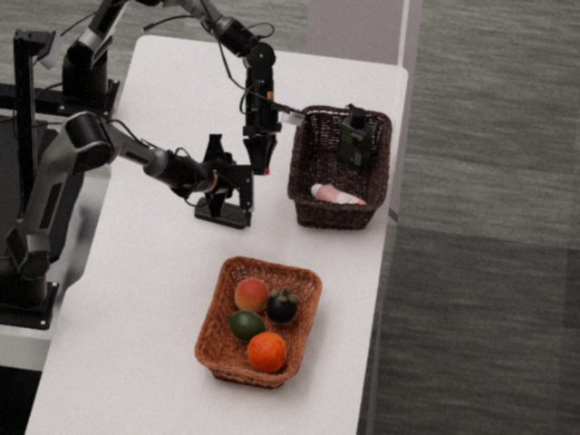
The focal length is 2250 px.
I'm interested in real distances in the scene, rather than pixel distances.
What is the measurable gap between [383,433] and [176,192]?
1.168 m

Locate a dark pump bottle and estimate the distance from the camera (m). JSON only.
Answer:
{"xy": [361, 140], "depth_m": 4.671}

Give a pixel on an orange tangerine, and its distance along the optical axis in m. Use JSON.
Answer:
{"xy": [263, 346], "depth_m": 4.264}

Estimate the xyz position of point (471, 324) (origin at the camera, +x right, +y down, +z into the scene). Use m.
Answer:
(0.442, 0.261, 5.471)

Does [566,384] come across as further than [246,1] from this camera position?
No

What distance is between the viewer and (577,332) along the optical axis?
547.1 cm

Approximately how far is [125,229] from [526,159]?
164.4cm

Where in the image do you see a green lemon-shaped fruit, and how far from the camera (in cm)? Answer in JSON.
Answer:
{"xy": [246, 324], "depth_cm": 430.7}

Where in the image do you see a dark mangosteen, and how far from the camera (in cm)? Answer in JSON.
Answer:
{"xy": [285, 308], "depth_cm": 434.5}

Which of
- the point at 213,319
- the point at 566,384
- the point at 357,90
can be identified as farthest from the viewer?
the point at 566,384

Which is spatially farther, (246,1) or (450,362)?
(246,1)

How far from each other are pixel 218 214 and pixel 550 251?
4.870ft

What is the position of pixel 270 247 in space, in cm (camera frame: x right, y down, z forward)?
(-4.0, 6.2, 456.5)

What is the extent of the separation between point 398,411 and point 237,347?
983mm

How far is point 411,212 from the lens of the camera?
5.743m

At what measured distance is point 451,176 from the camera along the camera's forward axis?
230.25 inches

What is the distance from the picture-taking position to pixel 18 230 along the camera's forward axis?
4.232 metres

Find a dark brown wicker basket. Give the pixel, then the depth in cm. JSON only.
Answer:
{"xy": [319, 213], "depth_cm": 455.1}

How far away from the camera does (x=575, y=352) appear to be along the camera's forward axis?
5.424 meters

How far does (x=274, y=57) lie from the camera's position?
445.5 centimetres

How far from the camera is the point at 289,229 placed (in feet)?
15.108

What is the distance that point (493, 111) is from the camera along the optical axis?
6041mm
